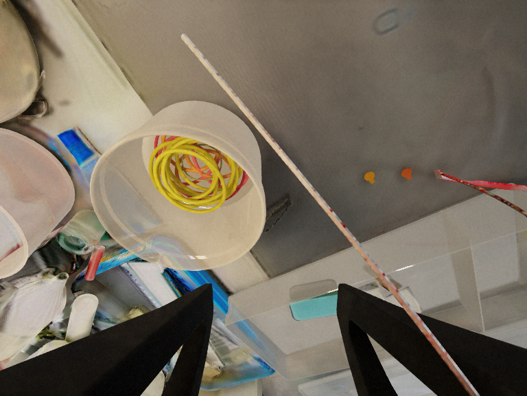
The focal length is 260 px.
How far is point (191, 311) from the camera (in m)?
0.078
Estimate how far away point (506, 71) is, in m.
0.122
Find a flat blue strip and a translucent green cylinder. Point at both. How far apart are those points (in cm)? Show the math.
Flat blue strip: pixel (87, 159), depth: about 13.9 cm
Translucent green cylinder: pixel (74, 240), depth: about 15.8 cm
Offset in the image plane: about 5.0 cm
Depth offset = 15.8 - 13.9 = 1.9 cm
Straight-line distance = sqrt(offset in the image plane^2 + depth offset^2) = sqrt(5.0^2 + 1.9^2) = 5.3 cm
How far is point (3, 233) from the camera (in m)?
0.120
